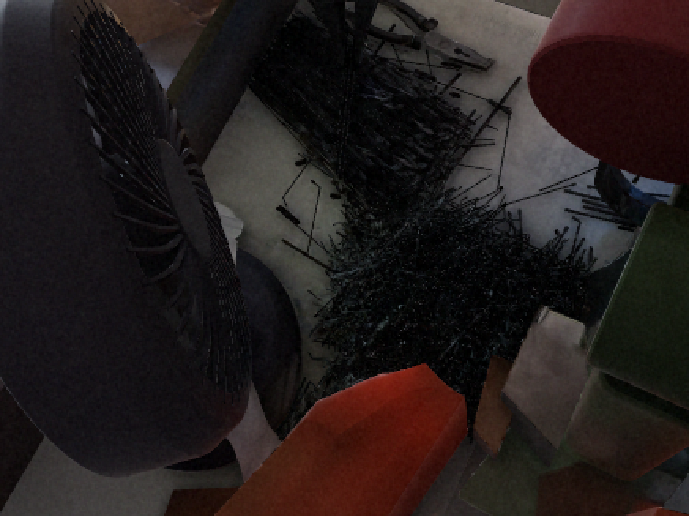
the orange packet @ <341, 501> range from camera:
732mm.
the box @ <549, 365> distance from lens:
721mm.
straight-line distance the box @ <549, 365> to the black rod @ <347, 120>:
342mm.
distance between the surface at <268, 269> and the orange packet @ <341, 501>:
255mm.
the surface at <568, 450> distance from viewpoint:
754mm.
d(the dark electric fan @ <117, 226>, the surface at <599, 269>):
512mm.
sensor-to-surface at <193, 431> distance:
539mm.
